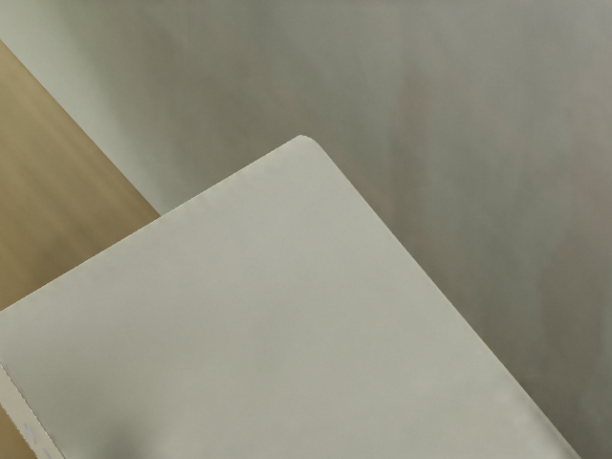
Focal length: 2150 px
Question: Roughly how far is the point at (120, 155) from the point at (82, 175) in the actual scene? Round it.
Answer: Between the point at (120, 155) and the point at (82, 175), the distance is 25 cm.

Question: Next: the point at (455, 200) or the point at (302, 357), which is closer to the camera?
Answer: In the depth comparison of the point at (455, 200) and the point at (302, 357), the closer one is the point at (302, 357).

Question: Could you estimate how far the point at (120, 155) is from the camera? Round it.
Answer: From the viewpoint of this photo, the point at (120, 155) is 77 cm away.

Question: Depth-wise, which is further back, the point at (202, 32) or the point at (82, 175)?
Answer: From the camera's viewpoint, the farther of the point at (202, 32) and the point at (82, 175) is the point at (202, 32).

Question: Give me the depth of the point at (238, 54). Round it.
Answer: The distance from the camera to the point at (238, 54) comes out to 62 cm.

